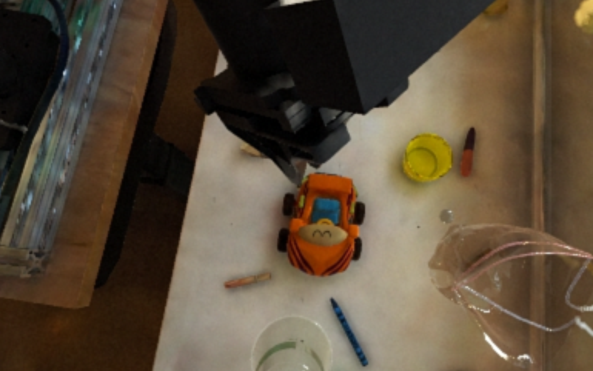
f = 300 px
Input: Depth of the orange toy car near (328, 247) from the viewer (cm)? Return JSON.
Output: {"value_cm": 30.7}
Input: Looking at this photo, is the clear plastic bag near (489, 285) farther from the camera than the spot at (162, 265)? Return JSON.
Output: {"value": false}
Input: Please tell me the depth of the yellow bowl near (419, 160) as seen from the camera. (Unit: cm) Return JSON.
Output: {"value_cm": 38.2}
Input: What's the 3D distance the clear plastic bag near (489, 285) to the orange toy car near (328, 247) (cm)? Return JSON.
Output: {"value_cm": 22.1}
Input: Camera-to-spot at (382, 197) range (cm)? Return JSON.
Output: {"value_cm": 37.6}
